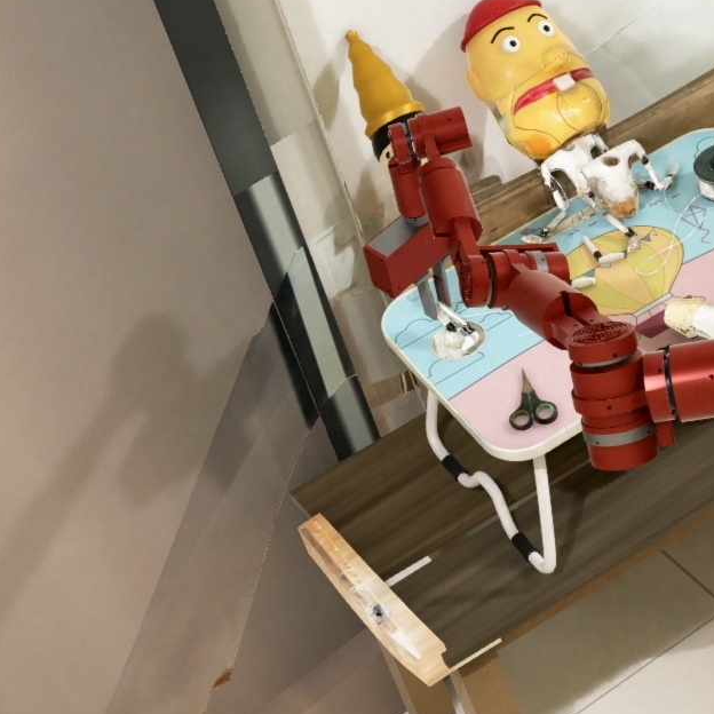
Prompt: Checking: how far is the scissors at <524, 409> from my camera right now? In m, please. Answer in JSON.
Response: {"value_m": 2.82}

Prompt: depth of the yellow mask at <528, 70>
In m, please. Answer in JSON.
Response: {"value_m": 3.11}

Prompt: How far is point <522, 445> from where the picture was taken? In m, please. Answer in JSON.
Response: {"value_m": 2.79}

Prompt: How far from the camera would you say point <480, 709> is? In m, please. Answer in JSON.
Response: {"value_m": 3.04}

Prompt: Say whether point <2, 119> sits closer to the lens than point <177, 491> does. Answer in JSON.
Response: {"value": true}

